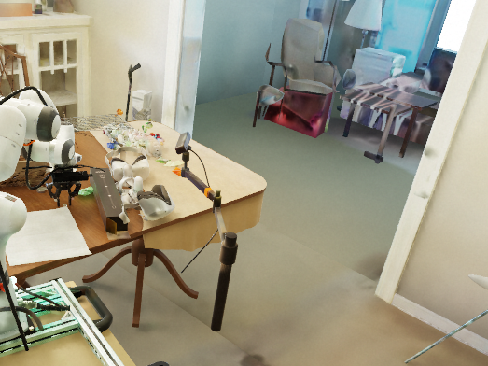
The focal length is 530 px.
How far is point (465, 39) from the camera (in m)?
2.491
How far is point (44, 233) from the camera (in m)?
1.969
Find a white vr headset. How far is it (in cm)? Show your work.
Position in the image: (157, 204)
Edge pixels: (144, 192), (148, 220)
Size in the image = sqrt((148 - 144)**2 + (220 - 192)**2) = 28 px
True size ~ 11.1 cm
Distance = focal length * true size / size in the image = 530 * 11.1 / 28 = 210.1 cm
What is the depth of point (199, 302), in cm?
303.4
